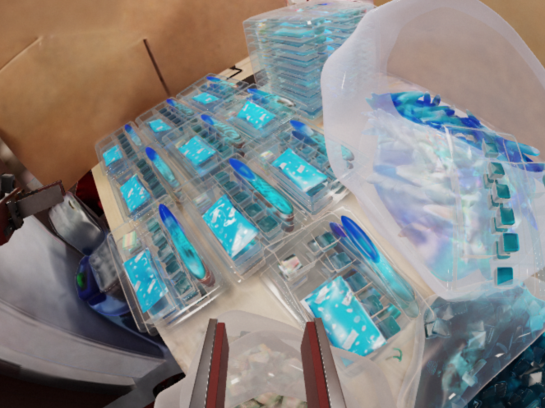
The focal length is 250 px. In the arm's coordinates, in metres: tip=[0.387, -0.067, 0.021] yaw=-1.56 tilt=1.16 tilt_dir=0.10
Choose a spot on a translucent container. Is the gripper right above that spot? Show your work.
Translucent container: pixel (486, 213)
Where the gripper would land: (279, 346)
Error right in the image ≈ 0.207 m
Error up in the image ≈ 0.082 m
Image right, in the arm's axes = (cos(yaw), sin(yaw)) = (cos(-1.56), sin(-1.56)) = (0.011, -1.000)
Image up, in the arm's axes = (-sin(yaw), cos(yaw)) = (1.000, 0.011)
Move = error right · image right + error up · image up = 0.207 · (0.011, -1.000) + 0.082 · (1.000, 0.011) = (0.084, -0.206) m
Target = tip + move = (0.387, -0.067) + (0.084, -0.206) = (0.471, -0.273) m
Length of the move = √(0.084² + (-0.206)²) = 0.222 m
Lined up (within 0.02 m)? 0.222 ≥ 0.02, so no
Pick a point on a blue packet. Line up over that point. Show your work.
Blue packet: pixel (355, 332)
Where the gripper would land: (279, 346)
Error right in the image ≈ 0.056 m
Error up in the image ≈ 0.010 m
Image right, in the arm's axes = (cos(yaw), sin(yaw)) = (cos(-1.56), sin(-1.56)) = (0.011, -1.000)
Image up, in the arm's axes = (-sin(yaw), cos(yaw)) = (1.000, 0.011)
Move = error right · image right + error up · image up = 0.056 · (0.011, -1.000) + 0.010 · (1.000, 0.011) = (0.011, -0.056) m
Target = tip + move = (0.387, -0.067) + (0.011, -0.056) = (0.398, -0.123) m
Length of the move = √(0.011² + (-0.056)²) = 0.057 m
Lined up before moving (within 0.02 m)? 0.057 ≥ 0.02, so no
